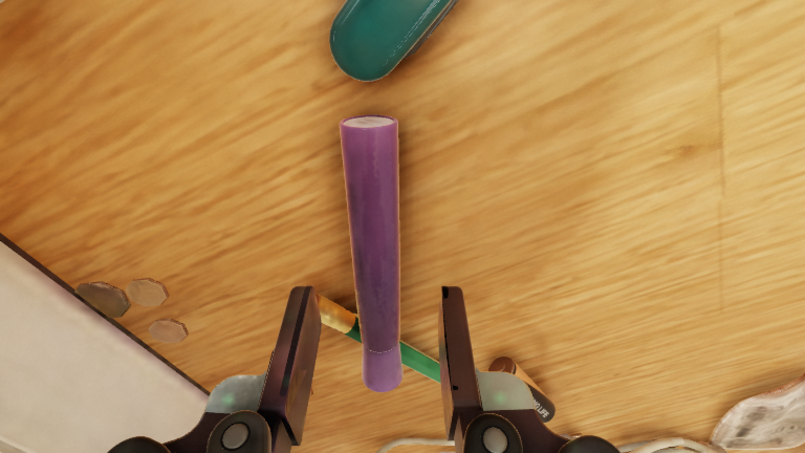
For this frame, decide whether the end effector is aligned with the purple marker located at (377, 245) to within 2 cm. (yes/no) Answer: yes
What's the approach-axis offset to the sachet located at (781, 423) from the fingertips? Answer in cm. Just the number. Answer: 1.8
How far laterally do the gripper fingers have to travel to be aligned with the white cable located at (648, 449)? Answer in cm. Just the number. Positive means right. Answer: 15.1
